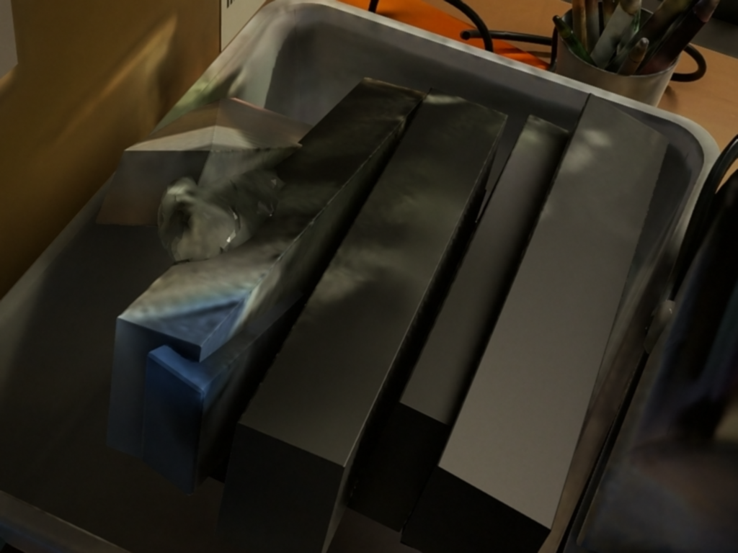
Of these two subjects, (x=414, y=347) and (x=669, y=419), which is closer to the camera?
(x=669, y=419)

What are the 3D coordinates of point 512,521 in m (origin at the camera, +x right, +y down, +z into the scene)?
(0.051, 0.088, 0.442)

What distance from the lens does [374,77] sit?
712 millimetres

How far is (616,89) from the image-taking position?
0.77 meters

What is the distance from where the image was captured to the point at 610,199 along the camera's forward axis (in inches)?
22.74

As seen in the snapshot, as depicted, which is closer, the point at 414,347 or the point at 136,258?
the point at 414,347

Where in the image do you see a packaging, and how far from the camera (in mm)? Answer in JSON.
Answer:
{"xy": [225, 171], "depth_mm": 537}

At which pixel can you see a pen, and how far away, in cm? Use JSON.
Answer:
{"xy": [618, 18], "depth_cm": 76.3}

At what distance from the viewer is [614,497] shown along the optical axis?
1.562 ft

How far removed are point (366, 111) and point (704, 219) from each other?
0.589 ft

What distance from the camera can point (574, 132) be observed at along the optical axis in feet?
1.97

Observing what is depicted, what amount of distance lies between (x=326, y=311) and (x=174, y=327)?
0.228 ft

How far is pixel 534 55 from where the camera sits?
898 millimetres

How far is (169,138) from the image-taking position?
56.7 cm

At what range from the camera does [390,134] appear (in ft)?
2.02

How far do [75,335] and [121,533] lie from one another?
0.321 ft

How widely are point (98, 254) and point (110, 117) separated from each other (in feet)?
0.35

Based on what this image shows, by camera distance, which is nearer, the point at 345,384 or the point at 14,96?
the point at 345,384

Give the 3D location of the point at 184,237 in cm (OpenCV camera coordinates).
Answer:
(-7.4, -1.6, 49.7)

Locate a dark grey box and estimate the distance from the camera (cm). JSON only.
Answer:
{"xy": [277, 403], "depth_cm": 46.3}
